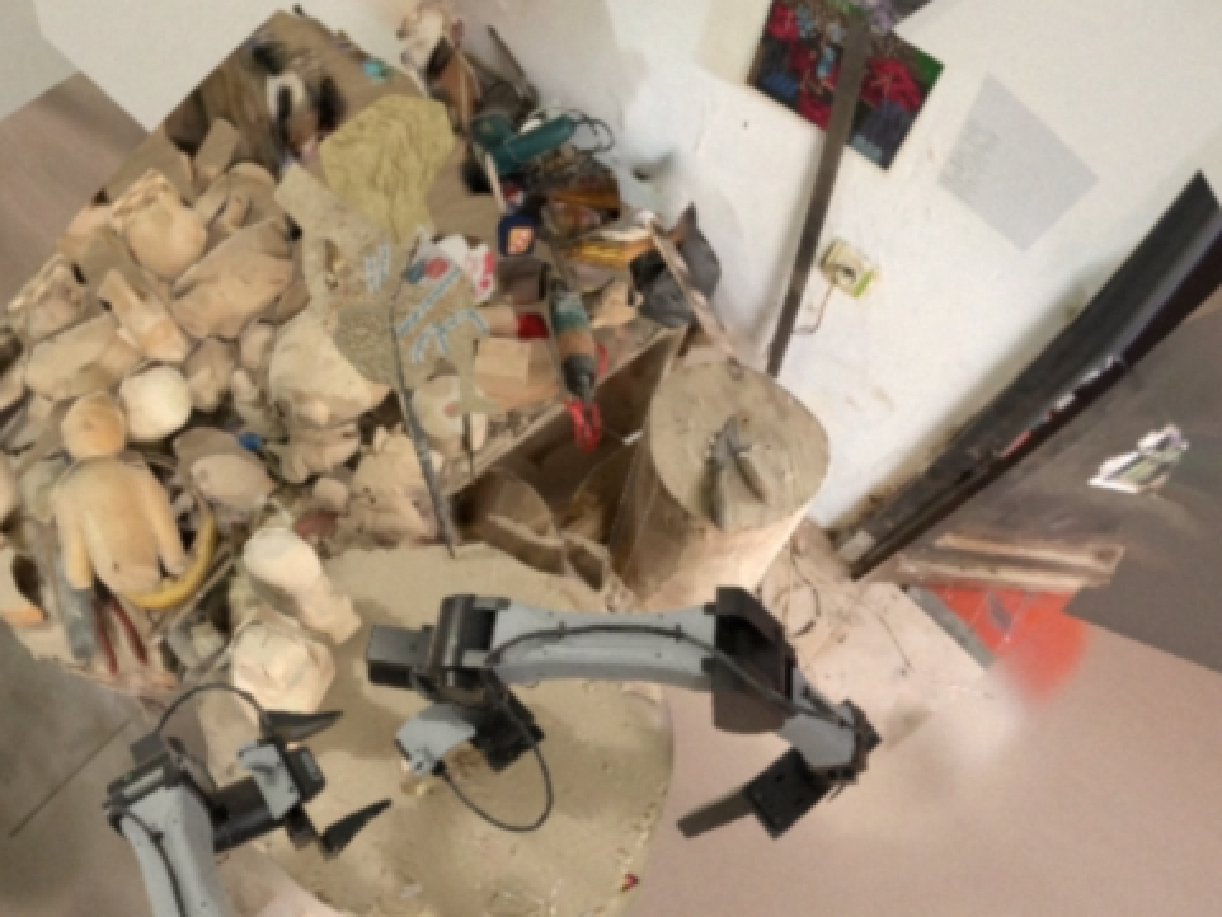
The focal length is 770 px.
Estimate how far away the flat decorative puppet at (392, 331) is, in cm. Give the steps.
Real span ~ 15.9 cm
Opposite edges: (333, 342), (480, 315)
Span in the image = sqrt((480 - 333)**2 + (342 - 315)**2) = 149 px
Distance from the camera = focal length * real span / span in the image = 770 * 15.9 / 149 = 82.2 cm
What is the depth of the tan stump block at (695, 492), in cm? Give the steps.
Real span ~ 30.5 cm
Opposite edges: (630, 473), (798, 523)
Span in the image = sqrt((798 - 630)**2 + (523 - 473)**2) = 175 px
Distance from the camera = focal length * real span / span in the image = 770 * 30.5 / 175 = 134.2 cm
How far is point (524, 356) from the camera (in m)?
1.176
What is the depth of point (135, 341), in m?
1.185
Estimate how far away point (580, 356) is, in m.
1.188
